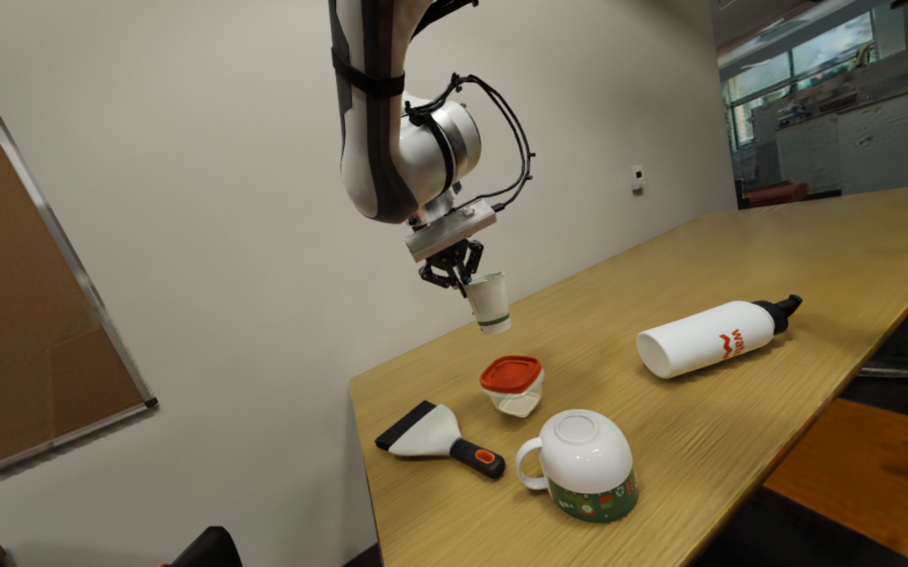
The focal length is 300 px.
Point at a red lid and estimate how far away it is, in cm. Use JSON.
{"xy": [508, 368], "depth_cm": 61.9}
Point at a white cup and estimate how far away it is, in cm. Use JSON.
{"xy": [487, 291], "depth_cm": 54.8}
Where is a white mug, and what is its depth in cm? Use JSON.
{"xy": [581, 485], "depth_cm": 35.3}
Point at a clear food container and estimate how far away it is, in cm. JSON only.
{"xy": [523, 403], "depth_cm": 55.3}
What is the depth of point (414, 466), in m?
0.543
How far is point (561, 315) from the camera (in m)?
0.991
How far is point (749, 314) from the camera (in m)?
0.532
